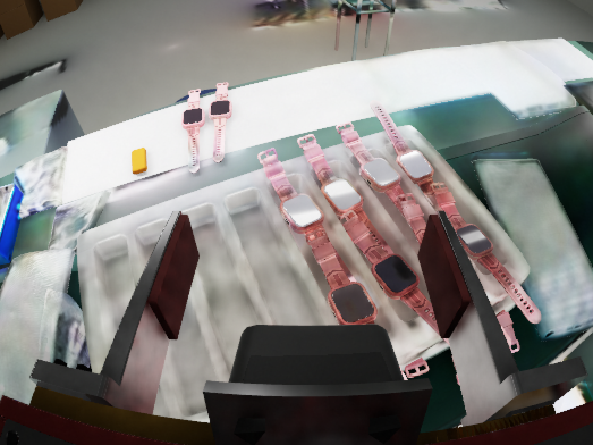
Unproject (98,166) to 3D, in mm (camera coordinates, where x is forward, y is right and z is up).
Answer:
(566, -362, 99)

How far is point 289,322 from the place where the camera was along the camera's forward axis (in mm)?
377

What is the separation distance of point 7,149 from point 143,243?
2.529ft

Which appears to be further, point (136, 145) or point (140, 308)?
point (136, 145)

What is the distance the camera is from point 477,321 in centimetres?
9.1

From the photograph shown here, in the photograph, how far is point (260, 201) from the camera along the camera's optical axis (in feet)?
1.51

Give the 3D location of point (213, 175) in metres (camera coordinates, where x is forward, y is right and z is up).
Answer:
(0.553, -0.134, 0.075)

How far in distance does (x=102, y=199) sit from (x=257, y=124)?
0.30 meters

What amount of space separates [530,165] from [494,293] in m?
0.31

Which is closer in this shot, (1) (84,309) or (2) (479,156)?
(1) (84,309)

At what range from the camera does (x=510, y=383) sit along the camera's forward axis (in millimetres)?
69

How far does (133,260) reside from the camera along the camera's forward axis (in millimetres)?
393

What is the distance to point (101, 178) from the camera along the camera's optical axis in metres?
0.55

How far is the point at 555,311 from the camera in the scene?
37.7 cm

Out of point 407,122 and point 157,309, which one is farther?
point 407,122

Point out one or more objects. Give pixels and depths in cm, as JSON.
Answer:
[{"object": "crumpled bag", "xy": [42, 186], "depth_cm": 53.1}, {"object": "pink watch", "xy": [475, 245], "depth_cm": 40.1}, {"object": "small bag", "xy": [69, 229], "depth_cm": 47.9}]

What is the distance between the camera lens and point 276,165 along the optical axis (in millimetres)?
458

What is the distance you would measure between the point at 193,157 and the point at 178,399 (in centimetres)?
39.0
